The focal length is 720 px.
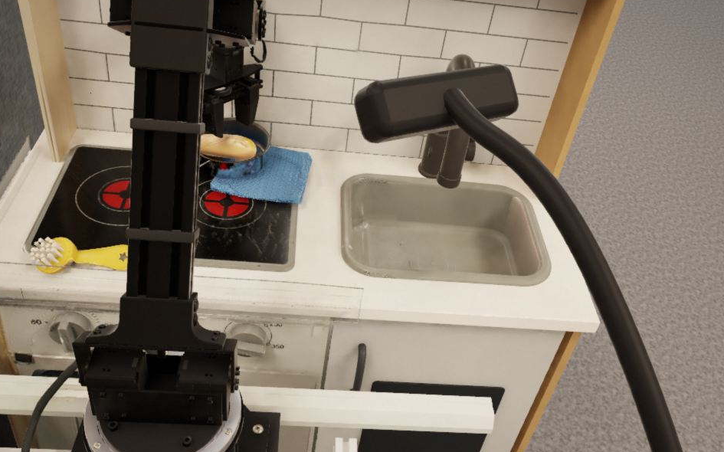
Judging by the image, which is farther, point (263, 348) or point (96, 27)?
point (96, 27)

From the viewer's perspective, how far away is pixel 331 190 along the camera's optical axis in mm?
885

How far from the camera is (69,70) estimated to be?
2.831 feet

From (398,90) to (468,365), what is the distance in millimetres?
540

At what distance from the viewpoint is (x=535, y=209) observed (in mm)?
907

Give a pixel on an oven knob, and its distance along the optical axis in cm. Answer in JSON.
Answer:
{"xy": [249, 343], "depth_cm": 76.4}

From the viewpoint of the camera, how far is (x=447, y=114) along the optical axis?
354 mm

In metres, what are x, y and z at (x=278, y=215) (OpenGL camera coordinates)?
(-0.096, 0.012, -0.830)

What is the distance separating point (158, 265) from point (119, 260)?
0.304 m

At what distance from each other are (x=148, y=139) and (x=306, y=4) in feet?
1.363

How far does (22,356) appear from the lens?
2.568 ft

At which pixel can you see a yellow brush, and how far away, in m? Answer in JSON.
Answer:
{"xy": [57, 253], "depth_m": 0.720}

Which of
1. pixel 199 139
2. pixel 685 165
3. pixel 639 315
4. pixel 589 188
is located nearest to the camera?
pixel 199 139

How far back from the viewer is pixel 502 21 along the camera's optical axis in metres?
0.835

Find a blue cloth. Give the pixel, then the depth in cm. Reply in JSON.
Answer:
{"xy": [285, 174], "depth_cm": 88.6}

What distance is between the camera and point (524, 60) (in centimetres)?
86.9

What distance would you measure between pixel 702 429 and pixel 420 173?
0.962m

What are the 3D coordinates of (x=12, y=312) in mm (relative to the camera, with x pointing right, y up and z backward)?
(-360, -89, -744)

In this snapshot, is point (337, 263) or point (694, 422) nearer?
point (337, 263)

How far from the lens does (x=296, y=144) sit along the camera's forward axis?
941 millimetres
